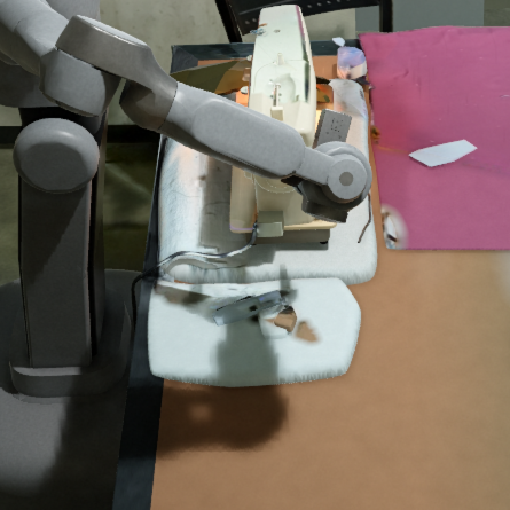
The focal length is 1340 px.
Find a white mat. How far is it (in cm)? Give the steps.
Location: (244, 343)
Edges: (148, 334), (358, 331)
Size in the image = sqrt((358 - 148)^2 + (334 - 331)^2) = 210 px
Actual size: about 33.4 cm
Distance from the camera = focal length * actual size / size in the image = 1340 * 33.4 / 210 = 213.1 cm
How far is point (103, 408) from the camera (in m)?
2.66
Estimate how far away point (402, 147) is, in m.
2.46
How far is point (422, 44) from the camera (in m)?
2.70
